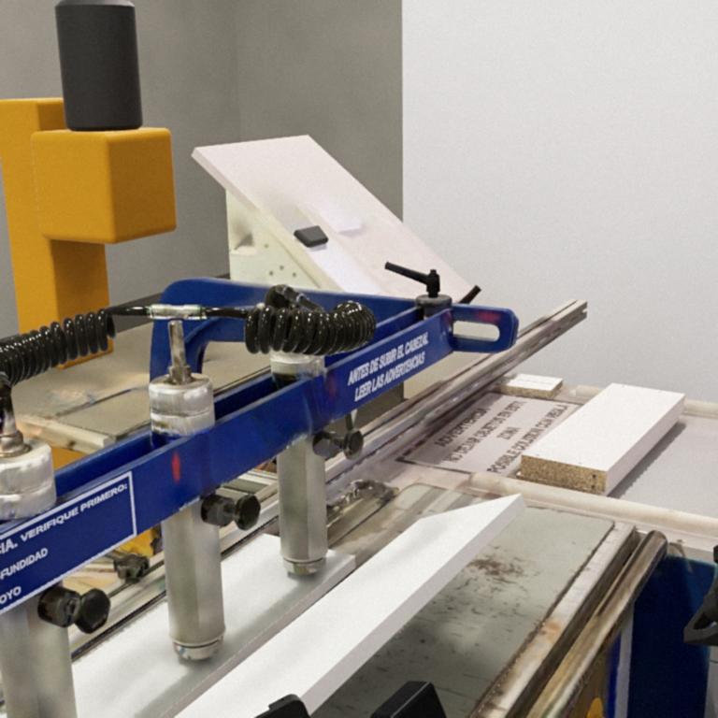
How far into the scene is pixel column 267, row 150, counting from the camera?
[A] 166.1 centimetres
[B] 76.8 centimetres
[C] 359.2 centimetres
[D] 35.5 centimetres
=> A
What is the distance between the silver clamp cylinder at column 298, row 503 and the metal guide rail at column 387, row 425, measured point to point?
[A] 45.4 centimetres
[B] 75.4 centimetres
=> A
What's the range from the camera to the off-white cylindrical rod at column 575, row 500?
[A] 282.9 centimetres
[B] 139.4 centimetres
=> B
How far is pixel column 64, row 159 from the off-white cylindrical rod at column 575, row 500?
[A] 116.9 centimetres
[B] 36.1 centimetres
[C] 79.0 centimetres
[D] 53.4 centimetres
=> A
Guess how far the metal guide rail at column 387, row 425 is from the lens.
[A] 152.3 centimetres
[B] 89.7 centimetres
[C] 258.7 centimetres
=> A
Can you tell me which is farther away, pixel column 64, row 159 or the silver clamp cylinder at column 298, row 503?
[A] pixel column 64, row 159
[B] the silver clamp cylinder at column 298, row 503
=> A
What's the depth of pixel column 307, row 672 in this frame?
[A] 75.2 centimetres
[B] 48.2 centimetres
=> A
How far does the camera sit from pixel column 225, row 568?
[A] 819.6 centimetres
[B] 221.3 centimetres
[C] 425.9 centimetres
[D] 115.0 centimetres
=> D
